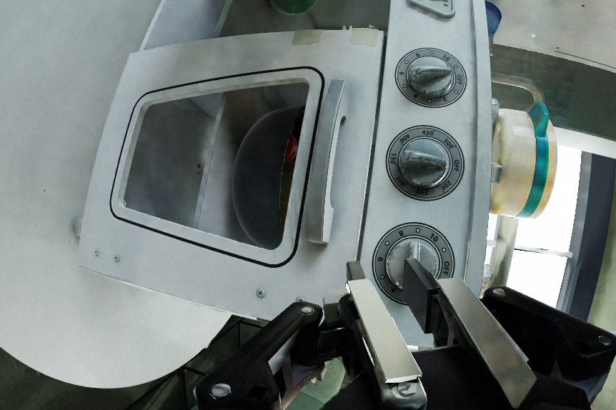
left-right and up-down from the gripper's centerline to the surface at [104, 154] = left 26.2 centimetres; up 6.3 centimetres
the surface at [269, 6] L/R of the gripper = left
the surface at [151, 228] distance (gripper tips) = 21.8 centimetres
